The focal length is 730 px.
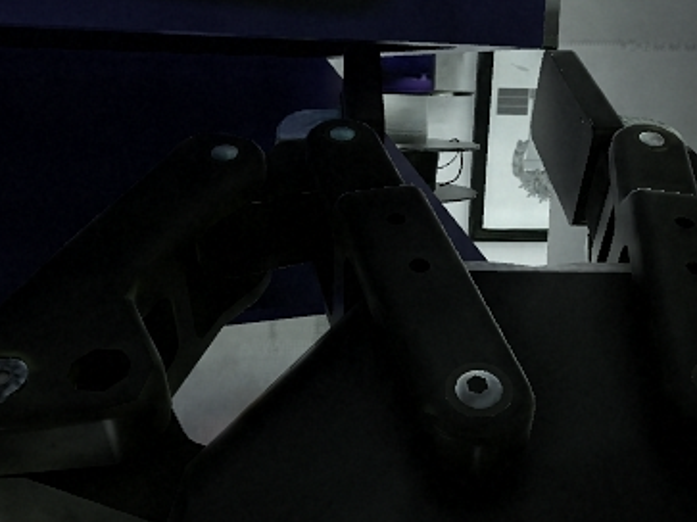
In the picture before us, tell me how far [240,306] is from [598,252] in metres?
0.060

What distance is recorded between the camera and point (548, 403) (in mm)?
78

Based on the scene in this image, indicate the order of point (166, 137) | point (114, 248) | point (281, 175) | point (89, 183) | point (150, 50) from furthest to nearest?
1. point (150, 50)
2. point (166, 137)
3. point (89, 183)
4. point (281, 175)
5. point (114, 248)

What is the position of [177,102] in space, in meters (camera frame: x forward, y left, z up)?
(0.211, 0.049, 0.046)

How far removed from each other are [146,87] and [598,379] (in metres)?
0.174

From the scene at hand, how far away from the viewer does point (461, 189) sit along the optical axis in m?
1.018

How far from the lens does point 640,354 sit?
0.084 metres

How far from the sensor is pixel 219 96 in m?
0.218

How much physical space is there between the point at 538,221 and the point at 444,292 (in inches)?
45.52

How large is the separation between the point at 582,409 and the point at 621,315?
0.055 ft

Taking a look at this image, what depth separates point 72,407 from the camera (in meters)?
0.075

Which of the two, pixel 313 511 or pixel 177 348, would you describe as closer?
pixel 313 511

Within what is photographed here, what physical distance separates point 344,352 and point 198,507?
23 mm

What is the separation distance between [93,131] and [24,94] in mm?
28

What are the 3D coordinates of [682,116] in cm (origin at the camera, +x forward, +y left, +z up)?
(23.1, -11.1, 4.8)

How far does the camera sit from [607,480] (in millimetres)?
71

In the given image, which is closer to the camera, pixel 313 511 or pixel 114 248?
pixel 313 511

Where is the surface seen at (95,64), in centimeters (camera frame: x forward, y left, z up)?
(22.5, 7.7, 6.1)

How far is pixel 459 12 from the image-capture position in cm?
13.0

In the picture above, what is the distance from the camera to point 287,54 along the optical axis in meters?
0.244

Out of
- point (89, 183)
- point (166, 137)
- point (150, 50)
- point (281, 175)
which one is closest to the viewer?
point (281, 175)

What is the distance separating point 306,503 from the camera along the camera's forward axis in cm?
7.0

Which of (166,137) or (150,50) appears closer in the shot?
(166,137)
